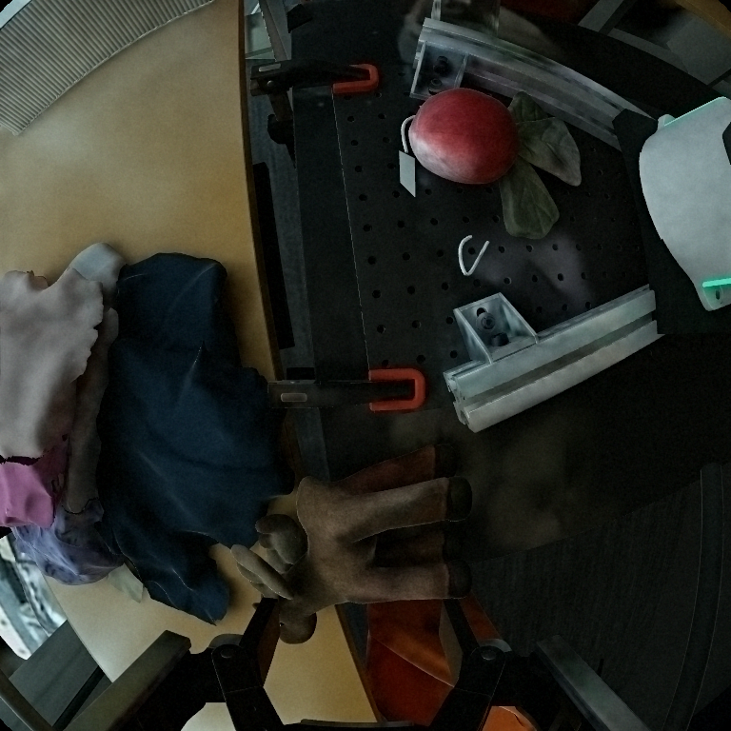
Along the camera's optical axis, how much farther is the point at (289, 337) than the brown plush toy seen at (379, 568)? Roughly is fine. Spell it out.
Eight centimetres
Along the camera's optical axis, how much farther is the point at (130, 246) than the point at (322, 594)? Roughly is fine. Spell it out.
Five centimetres
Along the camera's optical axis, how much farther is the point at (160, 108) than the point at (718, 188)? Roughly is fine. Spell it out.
Thirteen centimetres
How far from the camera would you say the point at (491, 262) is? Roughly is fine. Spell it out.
Twenty-five centimetres
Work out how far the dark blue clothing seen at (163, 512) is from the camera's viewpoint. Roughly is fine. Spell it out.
Twenty-five centimetres
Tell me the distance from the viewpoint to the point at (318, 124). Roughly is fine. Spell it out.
Twenty-five centimetres
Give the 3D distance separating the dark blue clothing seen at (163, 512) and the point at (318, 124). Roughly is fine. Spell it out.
Thirty-six centimetres
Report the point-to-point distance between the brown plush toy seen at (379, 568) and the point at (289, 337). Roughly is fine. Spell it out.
Twenty centimetres
